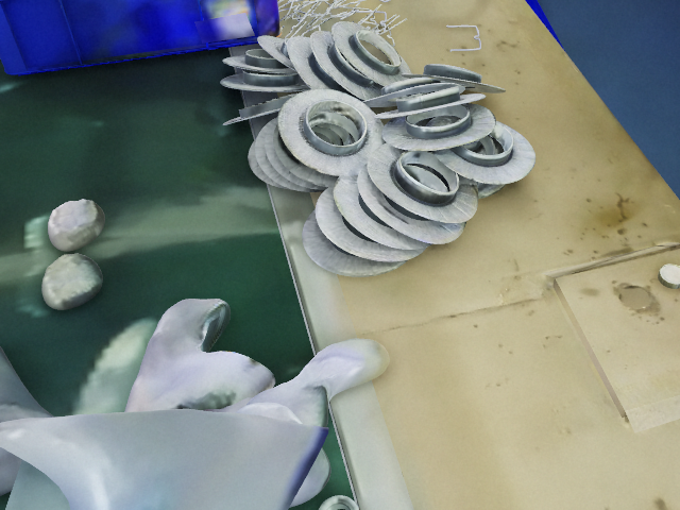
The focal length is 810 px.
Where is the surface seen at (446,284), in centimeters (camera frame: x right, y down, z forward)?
(10.9, 3.0, 83.0)

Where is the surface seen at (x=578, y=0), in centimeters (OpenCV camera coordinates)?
(73.9, -78.8, 252.2)

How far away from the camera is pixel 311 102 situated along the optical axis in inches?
36.24

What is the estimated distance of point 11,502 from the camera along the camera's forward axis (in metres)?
0.575

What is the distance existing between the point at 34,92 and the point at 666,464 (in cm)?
88.2

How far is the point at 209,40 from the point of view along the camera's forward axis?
1102 mm

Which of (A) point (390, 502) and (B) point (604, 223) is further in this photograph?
(B) point (604, 223)

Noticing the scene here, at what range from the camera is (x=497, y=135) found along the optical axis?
91.8cm

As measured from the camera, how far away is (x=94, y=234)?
0.890 metres

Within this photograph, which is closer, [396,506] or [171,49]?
[396,506]

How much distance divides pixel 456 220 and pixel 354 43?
31.3 cm

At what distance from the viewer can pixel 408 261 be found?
2.796 ft

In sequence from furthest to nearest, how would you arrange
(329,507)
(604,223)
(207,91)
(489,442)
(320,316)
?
(207,91) → (604,223) → (320,316) → (489,442) → (329,507)

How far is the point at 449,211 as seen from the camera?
2.748ft

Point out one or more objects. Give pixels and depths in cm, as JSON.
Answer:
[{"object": "piled ring", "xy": [487, 166], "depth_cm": 87.6}]

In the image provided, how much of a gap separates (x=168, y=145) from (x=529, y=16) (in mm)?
546

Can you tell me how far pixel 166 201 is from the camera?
36.76 inches

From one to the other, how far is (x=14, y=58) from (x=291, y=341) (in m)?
0.586
